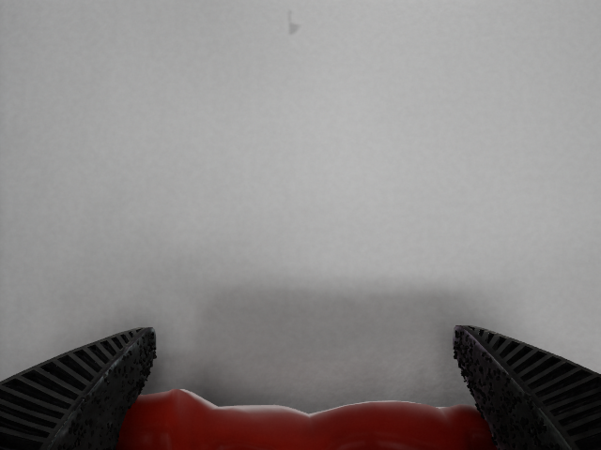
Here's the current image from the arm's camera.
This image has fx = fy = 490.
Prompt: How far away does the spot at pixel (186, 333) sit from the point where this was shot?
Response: About 6.6 inches.

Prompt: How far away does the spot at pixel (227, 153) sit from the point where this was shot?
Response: About 6.8 inches.

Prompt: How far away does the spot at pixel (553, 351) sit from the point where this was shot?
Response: About 6.6 inches.

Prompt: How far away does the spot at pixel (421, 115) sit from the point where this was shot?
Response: About 6.9 inches.

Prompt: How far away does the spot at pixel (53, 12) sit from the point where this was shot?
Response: About 7.0 inches.

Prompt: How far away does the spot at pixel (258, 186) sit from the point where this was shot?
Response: About 6.8 inches.

